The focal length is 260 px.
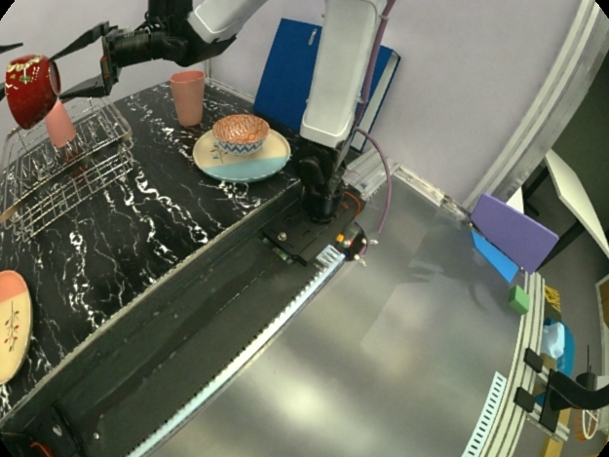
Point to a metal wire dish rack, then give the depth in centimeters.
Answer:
[44,184], 25.0 centimeters

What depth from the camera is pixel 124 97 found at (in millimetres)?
638

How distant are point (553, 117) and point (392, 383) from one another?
582mm

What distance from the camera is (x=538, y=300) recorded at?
0.415 meters

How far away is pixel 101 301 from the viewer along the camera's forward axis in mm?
281

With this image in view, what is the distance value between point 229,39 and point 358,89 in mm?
197

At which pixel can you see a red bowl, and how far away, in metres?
[51, 95], 0.189 metres

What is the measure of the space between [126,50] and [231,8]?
6.99 inches

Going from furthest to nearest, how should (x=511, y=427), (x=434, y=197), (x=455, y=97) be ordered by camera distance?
(x=434, y=197), (x=455, y=97), (x=511, y=427)

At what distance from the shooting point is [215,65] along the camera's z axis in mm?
846

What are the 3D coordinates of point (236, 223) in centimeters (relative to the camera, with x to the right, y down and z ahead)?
(-11.3, -0.8, 41.2)

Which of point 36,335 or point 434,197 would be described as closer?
point 36,335

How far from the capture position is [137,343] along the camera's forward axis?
261 millimetres

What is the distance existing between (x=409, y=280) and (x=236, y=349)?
0.292 metres

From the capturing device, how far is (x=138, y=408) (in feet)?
0.683

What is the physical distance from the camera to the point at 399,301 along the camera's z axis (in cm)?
37.0

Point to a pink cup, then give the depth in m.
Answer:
(181, 89), 0.470 m

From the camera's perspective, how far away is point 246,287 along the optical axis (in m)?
0.342

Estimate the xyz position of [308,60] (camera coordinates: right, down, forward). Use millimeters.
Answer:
(9, -396, 514)

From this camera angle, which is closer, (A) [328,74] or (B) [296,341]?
(A) [328,74]
